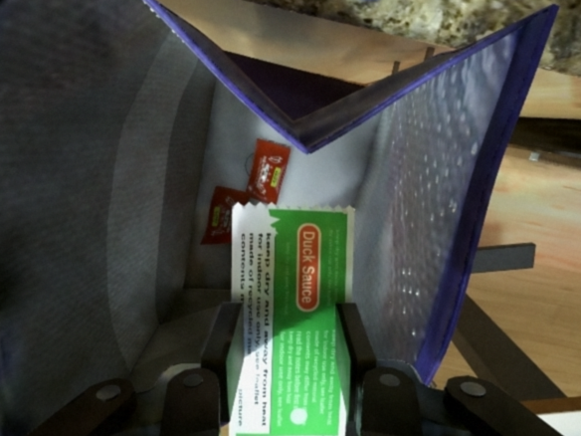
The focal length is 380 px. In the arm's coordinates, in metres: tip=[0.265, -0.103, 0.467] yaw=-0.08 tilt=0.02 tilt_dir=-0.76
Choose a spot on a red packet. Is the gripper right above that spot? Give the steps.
Red packet: pixel (275, 158)
Spot straight below the gripper: (286, 168)
Gap right in the picture ~ -0.015 m
Gap up in the picture ~ 0.014 m
Picture right, in the arm's axes = (cos(yaw), sin(yaw)) = (cos(-0.08), sin(-0.08)) = (0.997, -0.080)
Picture up, in the arm's axes = (-sin(yaw), cos(yaw)) = (0.080, 0.997)
Move = gap right * picture right + gap up * picture up = -0.015 * (0.997, -0.080) + 0.014 * (0.080, 0.997) = (-0.014, 0.015) m
Target = tip + move = (0.265, -0.103) + (-0.014, 0.015) = (0.251, -0.088) m
Length of the move = sqrt((-0.014)**2 + 0.015**2) = 0.021 m
Lined up (within 0.02 m)? 0.021 >= 0.02, so no
